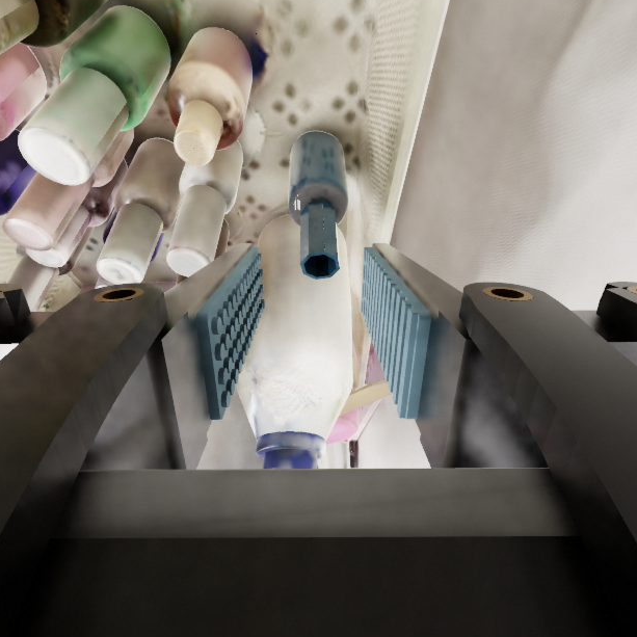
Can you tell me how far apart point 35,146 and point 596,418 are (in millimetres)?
128

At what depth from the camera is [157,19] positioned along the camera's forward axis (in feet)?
0.443

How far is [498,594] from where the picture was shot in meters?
0.017

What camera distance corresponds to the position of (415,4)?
0.103 meters

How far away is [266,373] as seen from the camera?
0.152 m

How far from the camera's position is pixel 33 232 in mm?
116

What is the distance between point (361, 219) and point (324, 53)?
0.263 ft

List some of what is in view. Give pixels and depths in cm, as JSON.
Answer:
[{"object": "blue polish bottle", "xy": [320, 191], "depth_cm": 14.8}, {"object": "green polish bottle", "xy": [141, 59], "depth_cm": 11.9}]

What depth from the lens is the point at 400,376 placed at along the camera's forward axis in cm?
6.5

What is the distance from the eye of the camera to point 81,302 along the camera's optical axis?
0.043m

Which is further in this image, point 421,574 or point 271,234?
point 271,234

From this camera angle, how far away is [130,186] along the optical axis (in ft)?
0.487

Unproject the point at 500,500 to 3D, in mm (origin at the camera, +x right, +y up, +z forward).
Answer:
(12, -12, 23)

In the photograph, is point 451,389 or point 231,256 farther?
point 231,256

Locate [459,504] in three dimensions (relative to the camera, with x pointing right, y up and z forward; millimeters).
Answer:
(9, -12, 23)

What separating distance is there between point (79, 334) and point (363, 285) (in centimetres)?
8.9

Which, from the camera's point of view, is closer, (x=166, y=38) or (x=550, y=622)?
(x=550, y=622)

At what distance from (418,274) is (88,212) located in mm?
157
